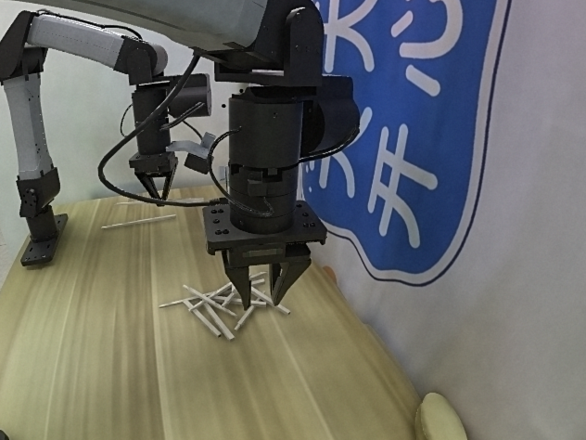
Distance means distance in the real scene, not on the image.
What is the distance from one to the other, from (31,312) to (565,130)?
0.67m

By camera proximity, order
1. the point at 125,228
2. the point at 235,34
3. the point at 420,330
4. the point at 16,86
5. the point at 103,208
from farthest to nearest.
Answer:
the point at 103,208 > the point at 125,228 > the point at 16,86 > the point at 420,330 > the point at 235,34

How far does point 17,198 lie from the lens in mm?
671

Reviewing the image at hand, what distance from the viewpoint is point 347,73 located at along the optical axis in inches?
16.58

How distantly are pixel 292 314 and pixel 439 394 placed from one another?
231 millimetres

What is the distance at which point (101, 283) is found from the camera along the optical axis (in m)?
0.47

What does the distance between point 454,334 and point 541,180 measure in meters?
0.17

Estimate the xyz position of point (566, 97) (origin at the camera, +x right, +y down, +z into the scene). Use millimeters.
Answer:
(199, -92, 172)

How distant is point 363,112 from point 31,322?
0.56 meters

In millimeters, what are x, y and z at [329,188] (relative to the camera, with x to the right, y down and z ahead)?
(57, -48, 508)

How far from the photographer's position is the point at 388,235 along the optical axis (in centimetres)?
39.2

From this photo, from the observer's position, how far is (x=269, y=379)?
352 millimetres

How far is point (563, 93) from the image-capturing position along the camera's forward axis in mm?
174

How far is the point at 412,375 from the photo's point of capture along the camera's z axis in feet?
1.18

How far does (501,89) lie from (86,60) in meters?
0.81

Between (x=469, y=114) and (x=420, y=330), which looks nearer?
(x=469, y=114)

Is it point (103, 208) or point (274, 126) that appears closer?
point (274, 126)

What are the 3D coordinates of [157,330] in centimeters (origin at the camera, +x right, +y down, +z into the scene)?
(-18.1, 14.7, 40.0)

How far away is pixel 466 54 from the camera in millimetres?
251

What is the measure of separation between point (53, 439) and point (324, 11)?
63.5 cm

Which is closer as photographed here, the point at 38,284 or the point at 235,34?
the point at 235,34

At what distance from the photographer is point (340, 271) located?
0.51 metres

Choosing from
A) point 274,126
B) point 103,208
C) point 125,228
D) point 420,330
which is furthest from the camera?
point 103,208
